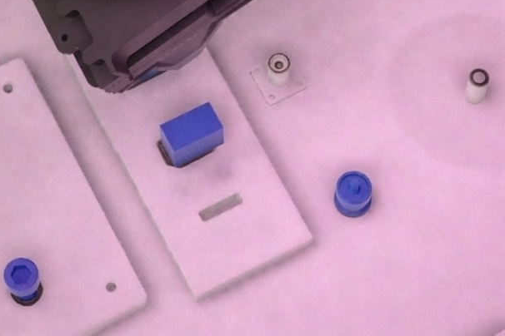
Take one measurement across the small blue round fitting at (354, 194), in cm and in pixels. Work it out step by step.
Actual size ≈ 1.5 cm
Opposite edges: (334, 194), (371, 194)
Apparent size = 371 - 334 = 37 px
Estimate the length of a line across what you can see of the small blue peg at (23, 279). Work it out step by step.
Actual size ≈ 1.3 cm
Opposite edges: (4, 279), (39, 279)
Apparent size = 39 - 4 = 35 px
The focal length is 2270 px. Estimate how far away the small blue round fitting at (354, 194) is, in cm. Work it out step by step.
Distance = focal length * actual size / apparent size = 2270 * 1.5 / 37 = 92.0 cm
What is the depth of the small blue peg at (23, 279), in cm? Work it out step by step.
Distance = focal length * actual size / apparent size = 2270 * 1.3 / 35 = 84.3 cm
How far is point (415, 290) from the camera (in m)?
0.856
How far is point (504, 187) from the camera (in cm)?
87.1
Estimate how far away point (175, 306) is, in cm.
85.5
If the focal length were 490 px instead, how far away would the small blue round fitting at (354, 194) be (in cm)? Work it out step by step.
Distance = focal length * actual size / apparent size = 490 * 1.5 / 37 = 19.9 cm
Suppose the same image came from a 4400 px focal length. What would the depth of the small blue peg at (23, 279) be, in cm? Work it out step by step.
Distance = focal length * actual size / apparent size = 4400 * 1.3 / 35 = 163.4 cm
